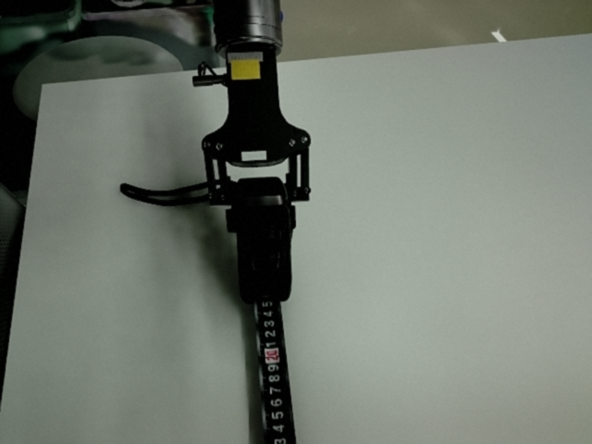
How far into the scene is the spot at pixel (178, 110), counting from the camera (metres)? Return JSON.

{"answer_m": 0.759}

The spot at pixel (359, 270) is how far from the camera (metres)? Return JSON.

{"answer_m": 0.581}

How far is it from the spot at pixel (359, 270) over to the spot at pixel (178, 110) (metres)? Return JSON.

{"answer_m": 0.322}

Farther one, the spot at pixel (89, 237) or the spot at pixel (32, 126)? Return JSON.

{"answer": "spot at pixel (32, 126)"}

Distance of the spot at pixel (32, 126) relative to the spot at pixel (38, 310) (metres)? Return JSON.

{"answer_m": 0.482}

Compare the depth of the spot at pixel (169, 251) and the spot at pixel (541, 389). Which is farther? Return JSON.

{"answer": "spot at pixel (169, 251)"}

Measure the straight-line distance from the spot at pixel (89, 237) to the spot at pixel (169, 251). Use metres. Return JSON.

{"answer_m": 0.081}

